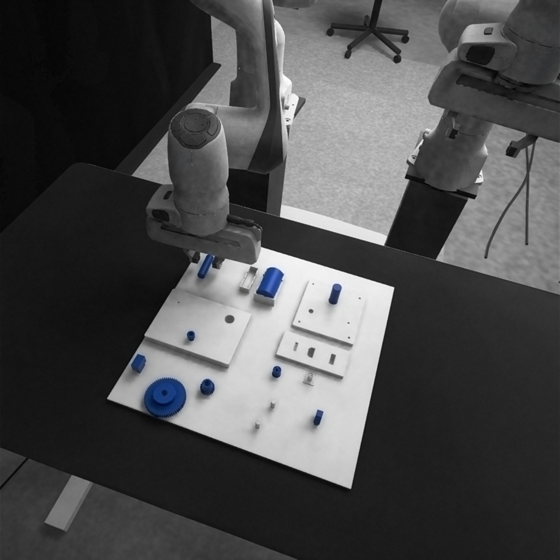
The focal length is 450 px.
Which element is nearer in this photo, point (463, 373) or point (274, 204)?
point (463, 373)

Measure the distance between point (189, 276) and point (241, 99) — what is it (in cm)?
52.1

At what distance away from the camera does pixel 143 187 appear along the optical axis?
39.04 inches

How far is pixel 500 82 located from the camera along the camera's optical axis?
0.587m

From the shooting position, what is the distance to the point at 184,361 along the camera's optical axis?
2.398ft

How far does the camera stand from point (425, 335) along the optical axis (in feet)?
2.649

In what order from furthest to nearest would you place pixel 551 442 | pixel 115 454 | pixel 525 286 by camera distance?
pixel 525 286
pixel 551 442
pixel 115 454

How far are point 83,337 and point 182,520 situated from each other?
2.844ft

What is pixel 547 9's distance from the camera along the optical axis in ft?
1.646

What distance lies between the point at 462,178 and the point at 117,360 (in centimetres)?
84.1

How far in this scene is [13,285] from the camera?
804 millimetres

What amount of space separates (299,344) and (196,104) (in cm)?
42.0

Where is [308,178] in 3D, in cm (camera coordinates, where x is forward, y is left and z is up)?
(239.9, -15.1, 54.6)

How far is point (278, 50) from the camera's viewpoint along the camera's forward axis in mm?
1018

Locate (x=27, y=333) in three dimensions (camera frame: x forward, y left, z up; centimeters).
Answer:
(74.6, 42.1, -8.9)

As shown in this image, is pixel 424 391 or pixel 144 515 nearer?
pixel 424 391

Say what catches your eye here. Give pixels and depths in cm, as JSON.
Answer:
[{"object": "thick blue cylinder", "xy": [272, 275], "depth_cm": 81.4}]

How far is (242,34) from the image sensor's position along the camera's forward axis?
63.2 cm
